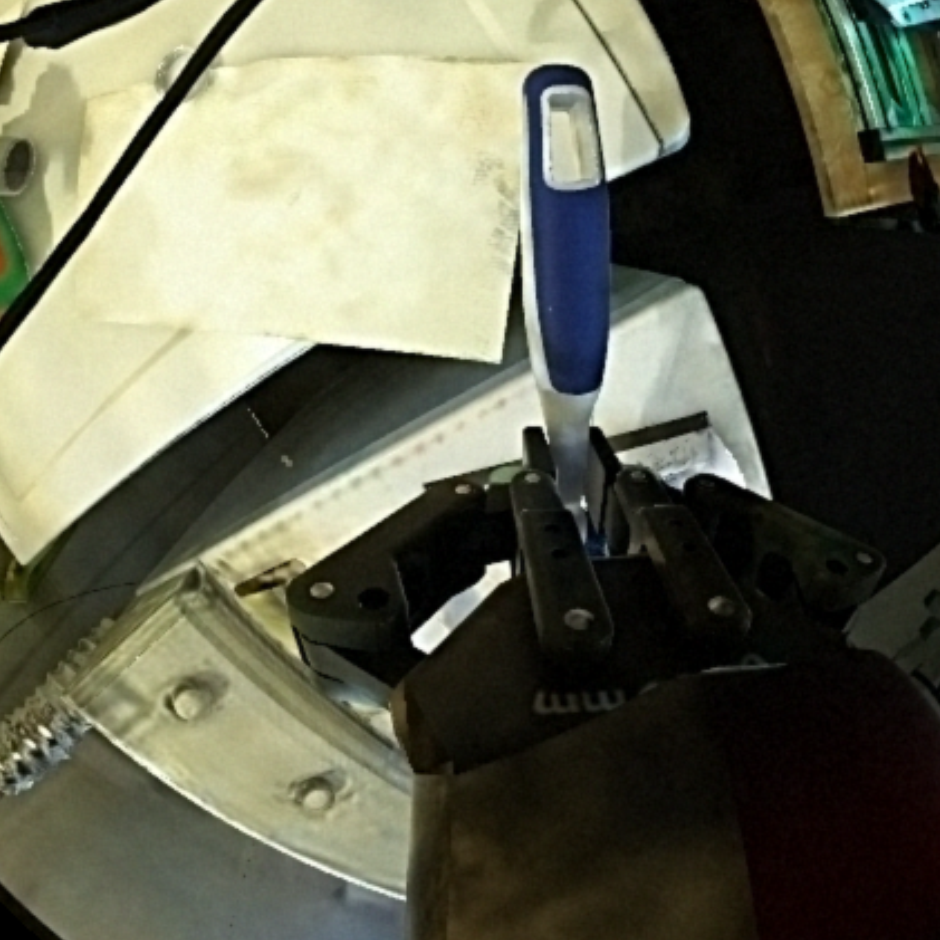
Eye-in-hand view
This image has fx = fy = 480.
Query: The clear jar at [16, 164] is the target. How far do I shift sideways and vertically to align? [cm]
Result: 33.2 cm to the left and 16.2 cm up
Query: how far is the clear jar at [16, 164] in front of gripper along the direction its pointing
[cm]
Result: Roughly 6.9 cm
